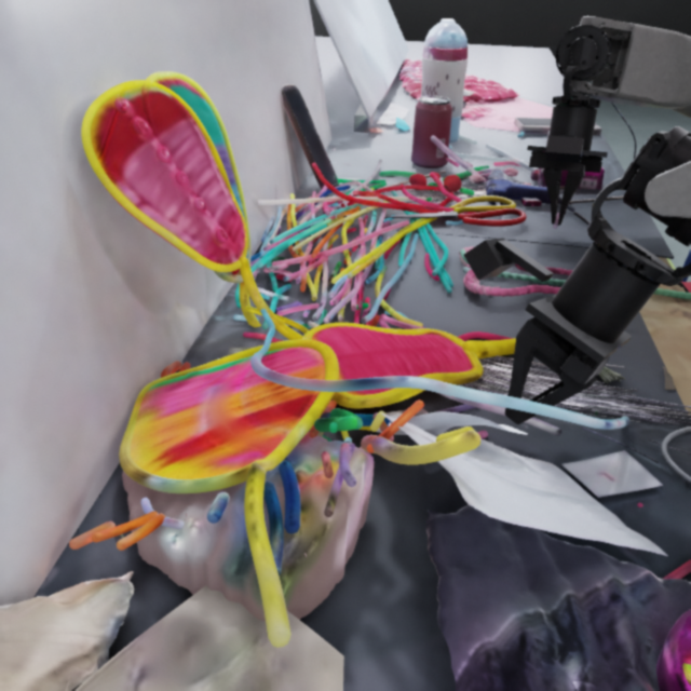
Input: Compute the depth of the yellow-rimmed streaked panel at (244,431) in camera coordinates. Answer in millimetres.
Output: Looks like 509 mm.
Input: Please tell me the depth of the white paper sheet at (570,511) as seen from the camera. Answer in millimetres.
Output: 467 mm or so.
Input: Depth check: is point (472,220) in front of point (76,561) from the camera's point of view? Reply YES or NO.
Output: NO.
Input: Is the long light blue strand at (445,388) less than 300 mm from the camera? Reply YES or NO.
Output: NO.
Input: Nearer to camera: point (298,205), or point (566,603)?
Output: The nearer one is point (566,603).
